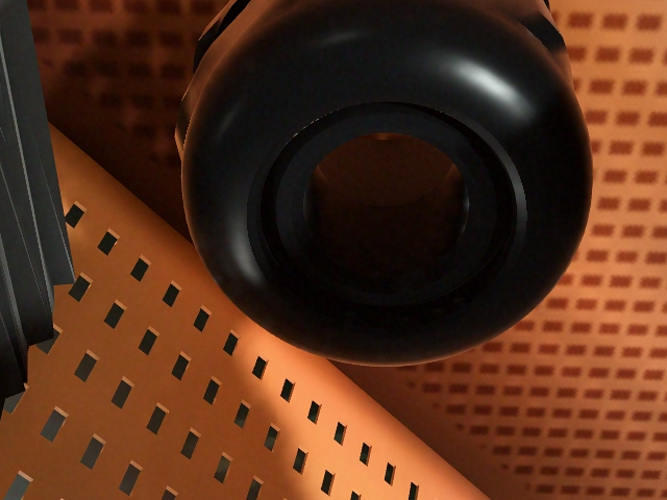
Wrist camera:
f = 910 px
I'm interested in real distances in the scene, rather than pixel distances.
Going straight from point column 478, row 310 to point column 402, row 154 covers 4 cm.
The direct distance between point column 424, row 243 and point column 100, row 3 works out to 6 cm.
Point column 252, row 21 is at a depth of 8 cm.
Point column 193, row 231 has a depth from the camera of 9 cm.
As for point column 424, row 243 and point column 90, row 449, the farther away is point column 90, row 449.
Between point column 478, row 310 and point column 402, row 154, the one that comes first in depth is point column 478, row 310.
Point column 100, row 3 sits 12 cm from the camera.
